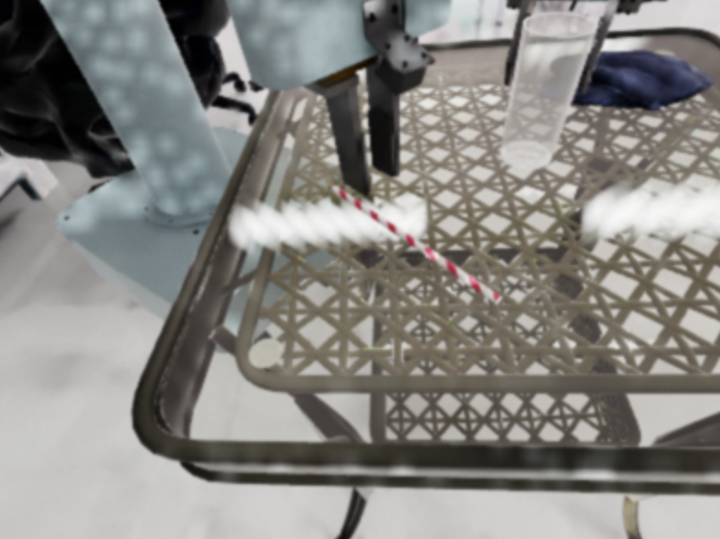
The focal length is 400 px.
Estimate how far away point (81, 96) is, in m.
0.77
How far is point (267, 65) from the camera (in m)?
0.22
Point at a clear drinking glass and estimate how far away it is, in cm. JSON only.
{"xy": [545, 92], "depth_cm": 34.7}
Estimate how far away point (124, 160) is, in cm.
96.6
